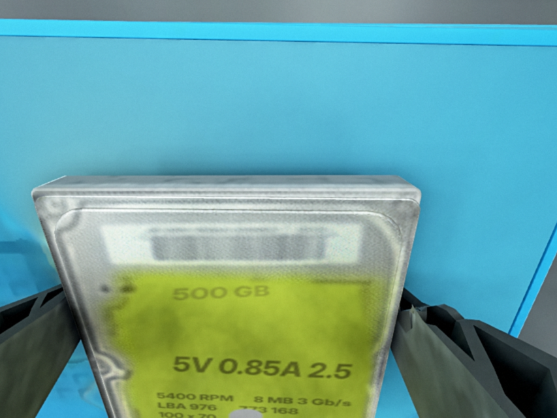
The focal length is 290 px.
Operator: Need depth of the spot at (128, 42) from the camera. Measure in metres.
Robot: 0.060 m
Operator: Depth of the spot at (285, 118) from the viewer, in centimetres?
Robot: 6.8 cm
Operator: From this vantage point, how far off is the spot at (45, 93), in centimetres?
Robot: 6.3 cm
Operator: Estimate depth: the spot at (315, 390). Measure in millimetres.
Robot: 69 mm
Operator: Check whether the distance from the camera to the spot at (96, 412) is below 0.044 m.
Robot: No
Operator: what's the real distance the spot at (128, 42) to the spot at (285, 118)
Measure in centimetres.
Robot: 3.7 cm
